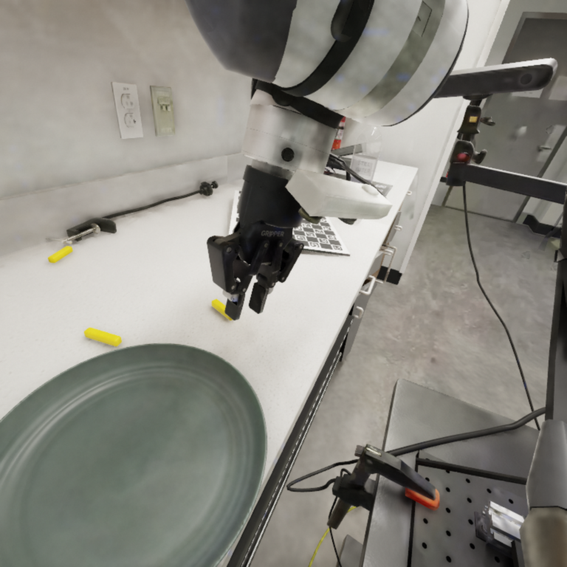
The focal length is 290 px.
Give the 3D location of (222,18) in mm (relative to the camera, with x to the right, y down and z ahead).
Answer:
(-30, -131, 144)

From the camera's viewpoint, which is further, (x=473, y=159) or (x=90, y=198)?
(x=90, y=198)

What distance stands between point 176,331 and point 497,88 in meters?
0.59

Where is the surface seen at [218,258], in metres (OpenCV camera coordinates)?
(-0.065, -0.025, 0.294)

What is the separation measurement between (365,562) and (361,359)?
1.35 metres

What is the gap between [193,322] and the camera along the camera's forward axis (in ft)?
1.52

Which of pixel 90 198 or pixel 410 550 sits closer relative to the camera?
pixel 410 550

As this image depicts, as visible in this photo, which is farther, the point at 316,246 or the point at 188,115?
the point at 188,115

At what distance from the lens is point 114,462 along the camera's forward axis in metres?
0.28

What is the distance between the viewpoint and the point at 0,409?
317 millimetres

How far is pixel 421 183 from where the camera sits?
6.365 feet

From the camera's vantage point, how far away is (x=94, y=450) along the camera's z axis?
287 mm

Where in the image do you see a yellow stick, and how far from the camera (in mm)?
(95, 334), 404 mm

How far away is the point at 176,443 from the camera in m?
0.30

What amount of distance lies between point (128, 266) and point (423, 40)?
0.57 meters

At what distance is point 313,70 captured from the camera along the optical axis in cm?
17.0

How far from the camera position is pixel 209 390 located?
35.7cm

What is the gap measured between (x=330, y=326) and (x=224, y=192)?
728mm
